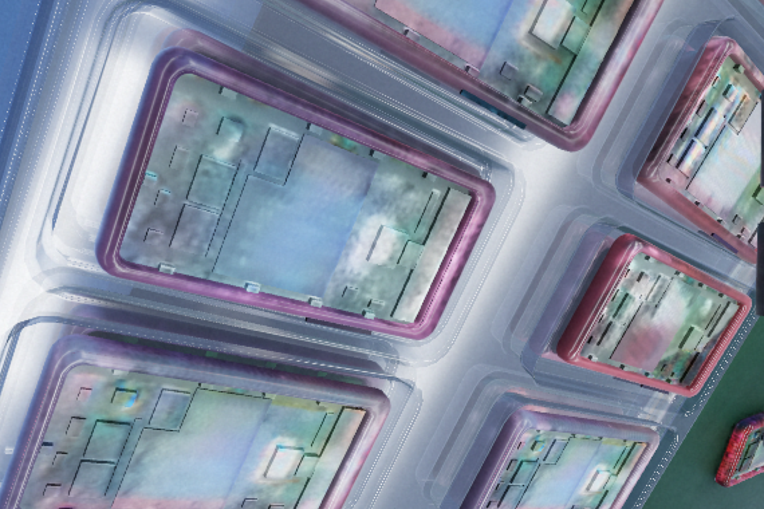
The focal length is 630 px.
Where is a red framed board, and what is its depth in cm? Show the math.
Pixel: (677, 350)
Opposite edges: (625, 378), (687, 262)
Size in pixels = √((687 - 625)² + (378 - 262)²) = 132 px
Physical size ≈ 6.2 cm
Depth = focal length · physical size / size in pixels = 630 · 6.2 / 132 = 29.6 cm
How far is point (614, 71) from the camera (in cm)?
20.5
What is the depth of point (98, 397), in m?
0.186
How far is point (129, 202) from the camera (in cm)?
16.3
